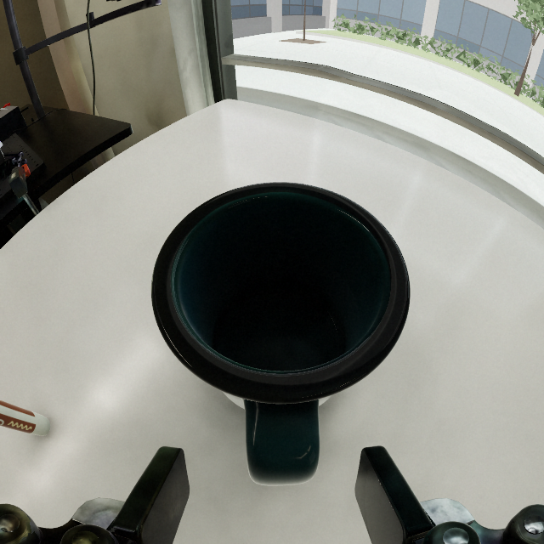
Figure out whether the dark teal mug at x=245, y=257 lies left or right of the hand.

left

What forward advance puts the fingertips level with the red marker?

about 4.2 centimetres

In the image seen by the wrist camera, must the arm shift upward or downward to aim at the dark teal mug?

up

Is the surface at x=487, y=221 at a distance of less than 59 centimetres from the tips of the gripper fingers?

yes

